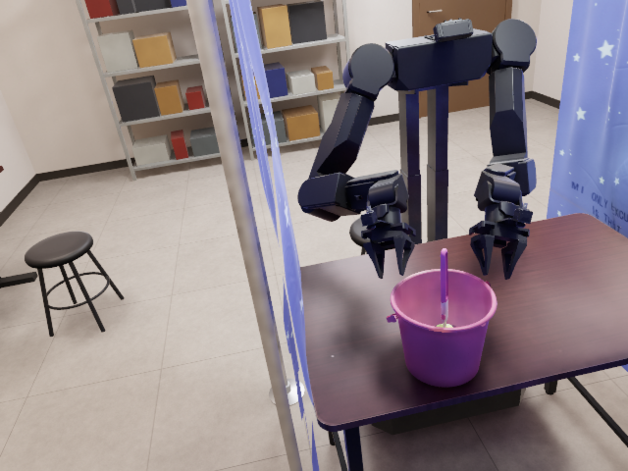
1. How far is the surface at (226, 132) located from the surface at (541, 456)? A rough figure will do. Answer in a sentence.
Measured point to point, the surface at (226, 132) and the surface at (541, 456) are 1.6 m apart.
2. In terms of distance to the camera, which is greater: the surface at (541, 456) or the surface at (561, 297)? Answer in a sentence.
Between the surface at (541, 456) and the surface at (561, 297), the more distant from the lens is the surface at (541, 456).
3. Tell me the distance between the camera and the surface at (504, 60). A rough figure will do. Answer in a sentence.
Judging by eye, the surface at (504, 60) is 1.3 m from the camera.
